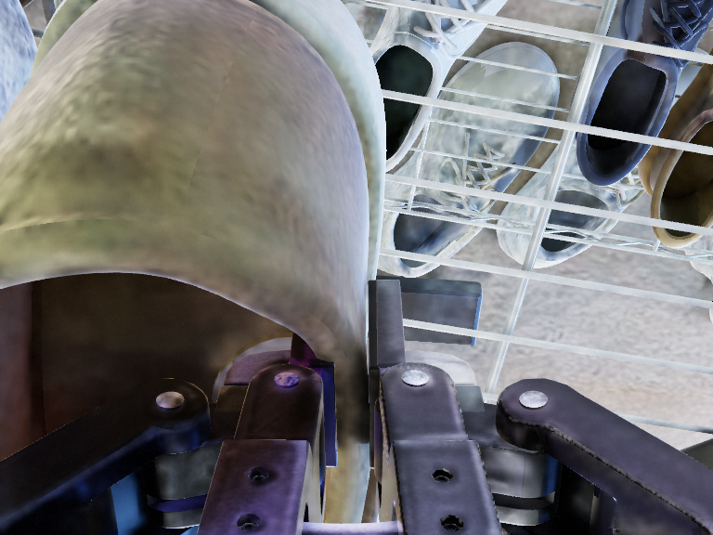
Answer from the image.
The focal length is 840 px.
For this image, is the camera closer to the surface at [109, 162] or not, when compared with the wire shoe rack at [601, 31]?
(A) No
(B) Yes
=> (B) Yes
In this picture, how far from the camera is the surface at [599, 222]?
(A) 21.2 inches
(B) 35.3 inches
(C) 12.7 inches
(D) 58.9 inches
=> (B) 35.3 inches
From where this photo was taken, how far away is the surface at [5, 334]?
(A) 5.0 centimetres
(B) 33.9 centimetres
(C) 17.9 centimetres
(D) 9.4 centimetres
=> (C) 17.9 centimetres
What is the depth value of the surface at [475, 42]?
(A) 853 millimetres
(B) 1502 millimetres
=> (A) 853 millimetres
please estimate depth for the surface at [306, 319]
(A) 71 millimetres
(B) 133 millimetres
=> (B) 133 millimetres
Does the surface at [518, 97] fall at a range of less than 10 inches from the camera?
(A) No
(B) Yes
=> (A) No
